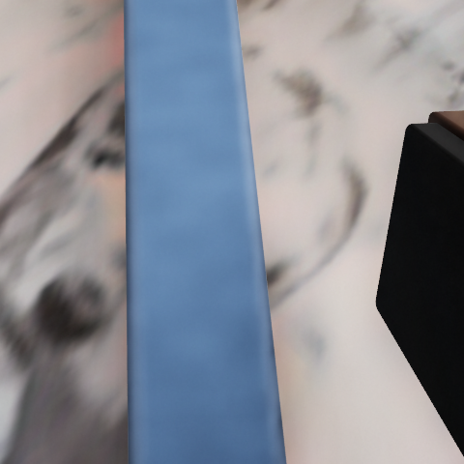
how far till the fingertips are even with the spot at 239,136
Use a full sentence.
Measured along the approach axis, the fingertips are short of the spot at 239,136 by 0.3 inches.
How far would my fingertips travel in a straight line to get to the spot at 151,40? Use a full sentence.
The straight-line distance between the gripper tips and the spot at 151,40 is 1.1 inches.
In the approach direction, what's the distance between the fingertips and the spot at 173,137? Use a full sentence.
The along-axis distance from the fingertips to the spot at 173,137 works out to 0.3 inches.
